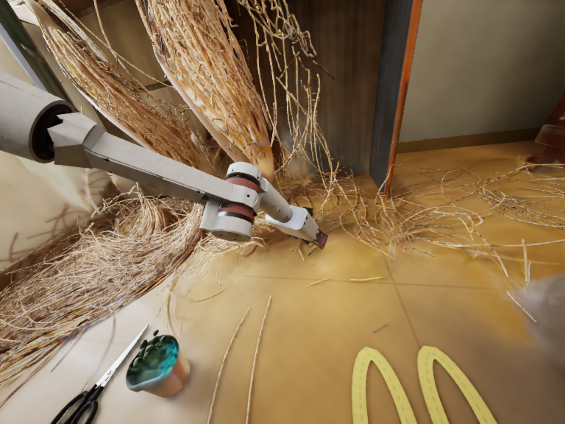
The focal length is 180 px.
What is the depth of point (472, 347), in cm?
27.5
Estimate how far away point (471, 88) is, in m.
0.89
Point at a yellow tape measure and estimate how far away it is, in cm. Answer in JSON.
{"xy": [485, 417], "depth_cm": 21.6}
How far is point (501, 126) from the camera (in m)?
0.94
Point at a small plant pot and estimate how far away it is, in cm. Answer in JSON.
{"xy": [160, 366], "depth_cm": 26.2}
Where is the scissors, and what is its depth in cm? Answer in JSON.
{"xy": [80, 410], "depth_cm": 27.5}
